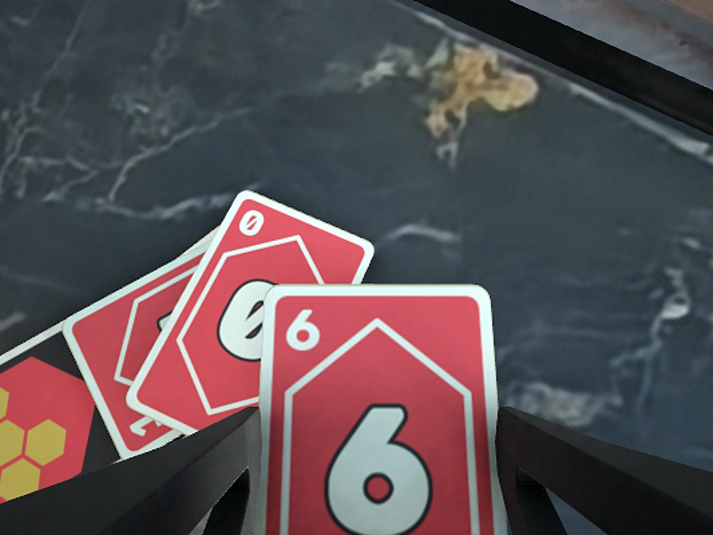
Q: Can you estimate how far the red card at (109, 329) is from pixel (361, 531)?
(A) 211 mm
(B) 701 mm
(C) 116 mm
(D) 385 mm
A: C
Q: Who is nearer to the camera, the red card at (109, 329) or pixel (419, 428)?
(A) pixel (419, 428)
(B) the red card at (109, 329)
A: A
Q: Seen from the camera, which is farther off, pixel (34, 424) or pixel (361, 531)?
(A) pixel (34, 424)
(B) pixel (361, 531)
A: A
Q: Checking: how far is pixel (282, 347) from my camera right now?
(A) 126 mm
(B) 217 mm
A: A
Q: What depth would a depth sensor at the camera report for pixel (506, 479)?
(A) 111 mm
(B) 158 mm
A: A
